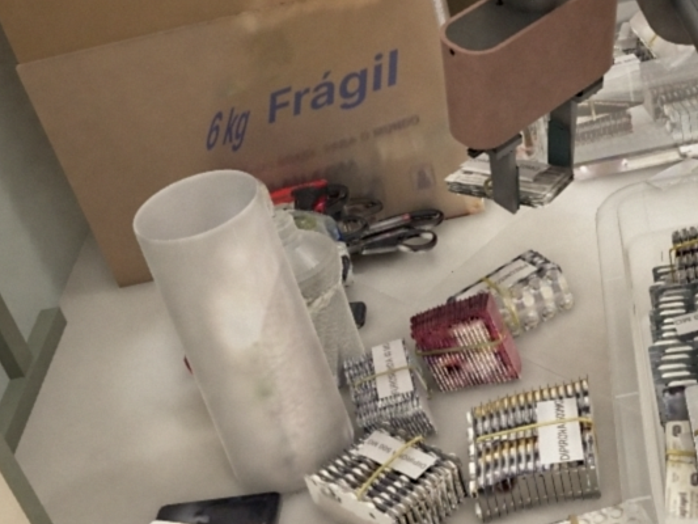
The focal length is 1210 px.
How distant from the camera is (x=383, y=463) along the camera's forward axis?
850mm

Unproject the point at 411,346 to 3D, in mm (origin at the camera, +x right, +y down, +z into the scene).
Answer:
(53, 71, 1017)

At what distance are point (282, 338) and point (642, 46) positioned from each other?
620 millimetres

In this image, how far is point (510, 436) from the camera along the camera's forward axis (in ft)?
2.77

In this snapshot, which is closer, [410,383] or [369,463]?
[369,463]

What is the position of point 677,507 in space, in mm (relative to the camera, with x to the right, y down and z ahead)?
(187, 140, 676)

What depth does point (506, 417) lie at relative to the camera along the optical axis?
0.86m

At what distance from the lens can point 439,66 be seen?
108.0 centimetres

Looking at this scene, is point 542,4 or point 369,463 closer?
point 542,4

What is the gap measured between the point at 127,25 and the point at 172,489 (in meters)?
0.41

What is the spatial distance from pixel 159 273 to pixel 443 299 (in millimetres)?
324

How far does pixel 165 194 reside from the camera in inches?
33.86

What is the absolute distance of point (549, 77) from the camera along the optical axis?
825mm

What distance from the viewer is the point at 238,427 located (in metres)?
0.87

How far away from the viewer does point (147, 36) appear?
108.0cm

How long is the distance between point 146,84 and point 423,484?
481 mm
